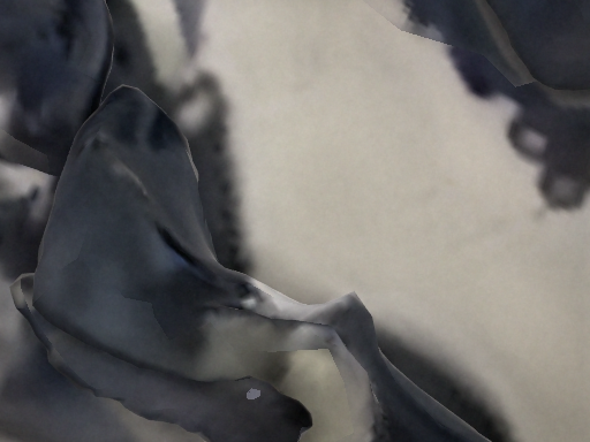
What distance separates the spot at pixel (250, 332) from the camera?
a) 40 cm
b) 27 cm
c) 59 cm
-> c
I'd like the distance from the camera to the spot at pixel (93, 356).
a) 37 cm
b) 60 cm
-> b
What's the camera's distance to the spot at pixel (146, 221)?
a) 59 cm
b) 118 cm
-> a
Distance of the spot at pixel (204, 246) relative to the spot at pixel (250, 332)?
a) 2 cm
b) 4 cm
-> b
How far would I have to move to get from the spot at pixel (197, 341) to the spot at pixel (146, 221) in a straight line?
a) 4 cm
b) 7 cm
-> a
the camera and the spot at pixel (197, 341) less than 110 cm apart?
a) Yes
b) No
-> a
